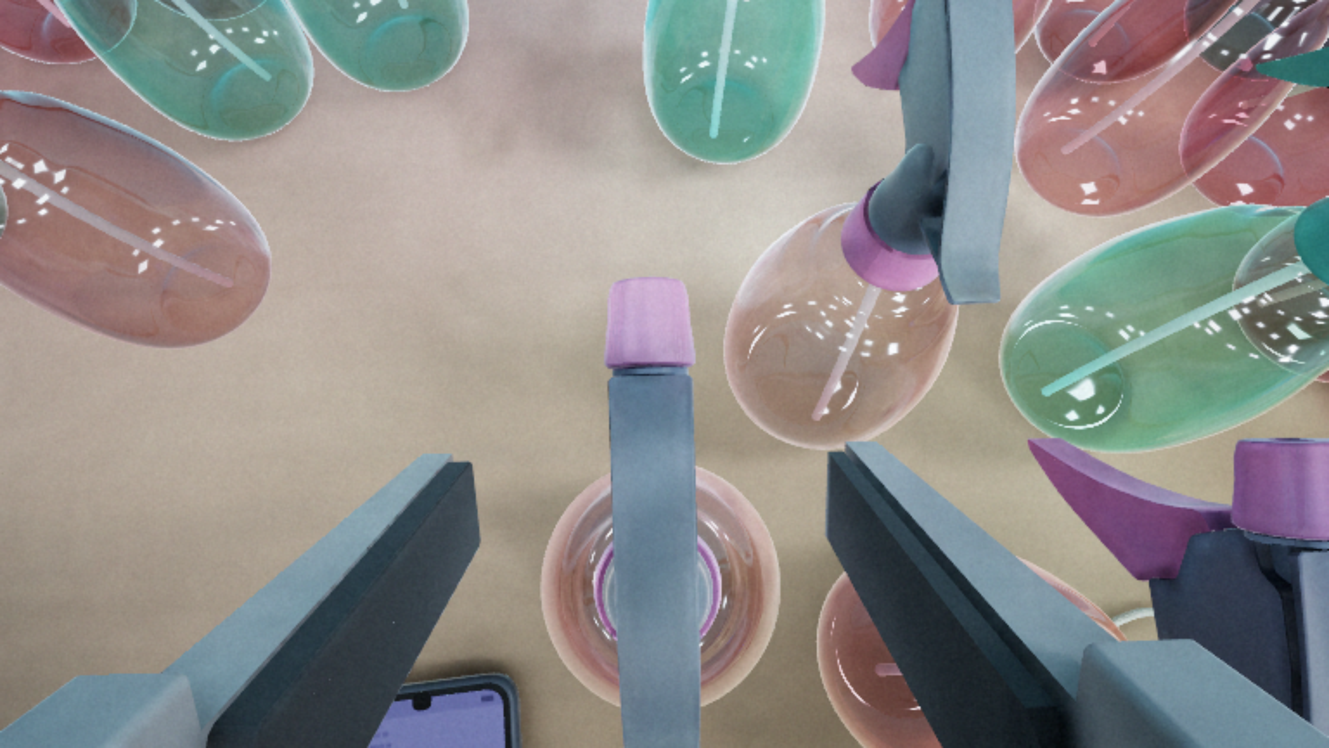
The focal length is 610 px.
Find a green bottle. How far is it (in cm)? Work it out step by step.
Pixel: (1146, 362)
Endpoints: (1135, 228), (1195, 439)
Apparent size = √((1195 - 1135)² + (439 - 228)²) = 219 px
Physical size ≈ 8.1 cm
Distance = focal length · physical size / apparent size = 610 · 8.1 / 219 = 22.6 cm
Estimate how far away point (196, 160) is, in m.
0.337
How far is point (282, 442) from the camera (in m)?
0.291
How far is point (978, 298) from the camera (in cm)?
13.3
